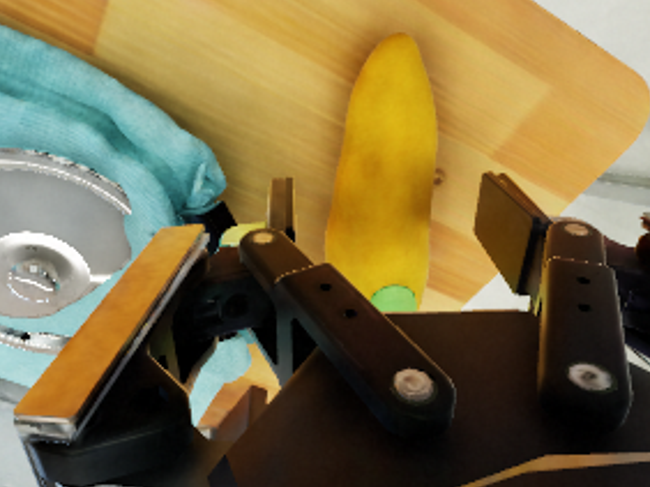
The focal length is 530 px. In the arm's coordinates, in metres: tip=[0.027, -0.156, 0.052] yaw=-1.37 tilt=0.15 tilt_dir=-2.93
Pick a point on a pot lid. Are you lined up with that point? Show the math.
Pot lid: pixel (17, 248)
Where the gripper would land: (375, 165)
Error right in the picture ~ -0.128 m
Error up in the picture ~ -0.020 m
Picture right, in the arm's axes = (cos(yaw), sin(yaw)) = (cos(-1.37), sin(-1.37)) = (0.199, -0.980)
Picture up, in the arm's axes = (-sin(yaw), cos(yaw)) = (0.980, 0.199)
Move = error right * picture right + error up * picture up = -0.128 * (0.199, -0.980) + (-0.020) * (0.980, 0.199) = (-0.045, 0.121) m
Target = tip + move = (0.027, -0.156) + (-0.045, 0.121) = (-0.018, -0.035) m
Distance to move = sqrt((-0.045)**2 + 0.121**2) = 0.129 m
Lined up (within 0.02 m)? 0.129 >= 0.02, so no
